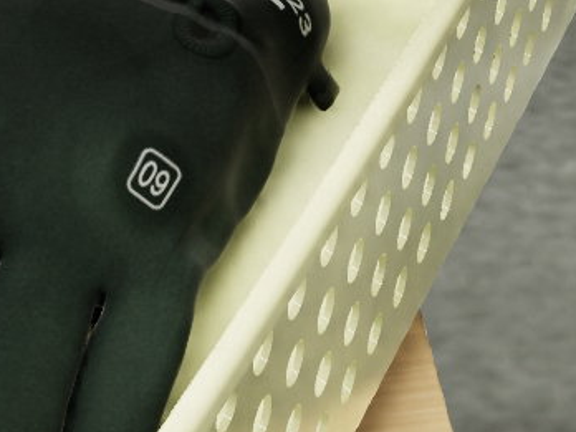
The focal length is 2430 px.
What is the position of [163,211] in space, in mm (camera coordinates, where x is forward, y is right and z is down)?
(486, -25, -1)

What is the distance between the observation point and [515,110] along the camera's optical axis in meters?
0.542

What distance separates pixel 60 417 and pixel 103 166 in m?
0.056

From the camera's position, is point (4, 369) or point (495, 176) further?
point (495, 176)

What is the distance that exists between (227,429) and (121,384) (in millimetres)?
82

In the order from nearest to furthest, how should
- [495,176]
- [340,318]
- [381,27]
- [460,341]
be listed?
[340,318]
[381,27]
[460,341]
[495,176]

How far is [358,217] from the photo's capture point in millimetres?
428

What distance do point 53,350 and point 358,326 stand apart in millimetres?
59

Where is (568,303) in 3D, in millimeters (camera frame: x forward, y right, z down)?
(1470, 170, 53)

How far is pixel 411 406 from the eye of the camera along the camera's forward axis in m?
0.508

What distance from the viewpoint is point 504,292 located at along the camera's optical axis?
1.483m

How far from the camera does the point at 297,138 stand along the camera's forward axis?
1.802ft

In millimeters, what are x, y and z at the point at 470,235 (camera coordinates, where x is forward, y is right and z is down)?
(1529, 115, 13)

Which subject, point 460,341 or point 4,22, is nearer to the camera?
point 4,22

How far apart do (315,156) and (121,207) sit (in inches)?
2.88

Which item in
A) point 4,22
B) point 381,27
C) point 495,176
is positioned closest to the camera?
point 4,22

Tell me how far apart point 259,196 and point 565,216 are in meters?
1.023

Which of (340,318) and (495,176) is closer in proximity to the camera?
(340,318)

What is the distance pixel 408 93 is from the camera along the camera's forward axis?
424mm

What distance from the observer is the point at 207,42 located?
520 millimetres

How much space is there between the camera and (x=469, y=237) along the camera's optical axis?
152.8 centimetres

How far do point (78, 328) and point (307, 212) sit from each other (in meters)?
0.088

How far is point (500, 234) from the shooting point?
5.015 feet
